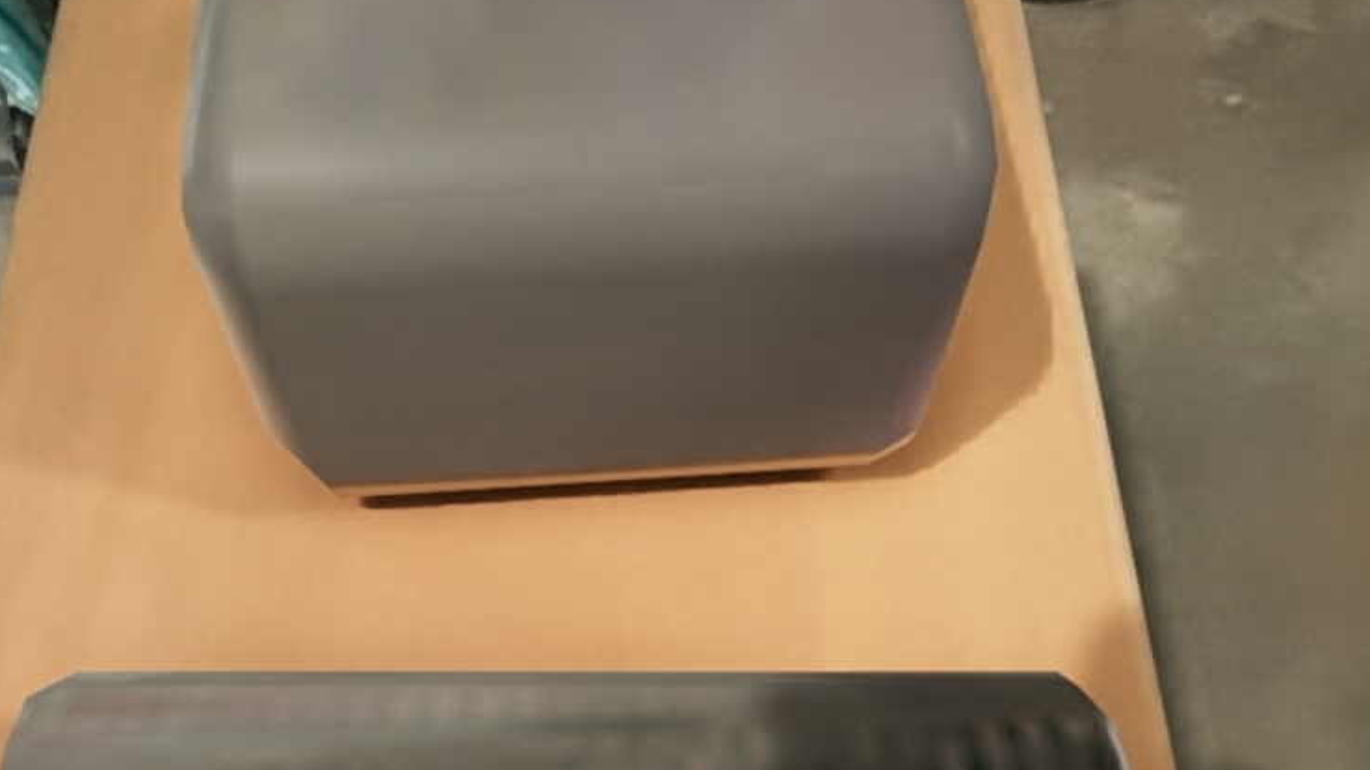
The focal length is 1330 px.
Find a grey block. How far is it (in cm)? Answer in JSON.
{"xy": [625, 75], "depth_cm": 11.0}
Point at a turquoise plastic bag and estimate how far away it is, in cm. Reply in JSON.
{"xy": [17, 58], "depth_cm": 90.6}
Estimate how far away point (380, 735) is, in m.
0.093
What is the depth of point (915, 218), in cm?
11.2
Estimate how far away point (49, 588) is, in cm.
14.6
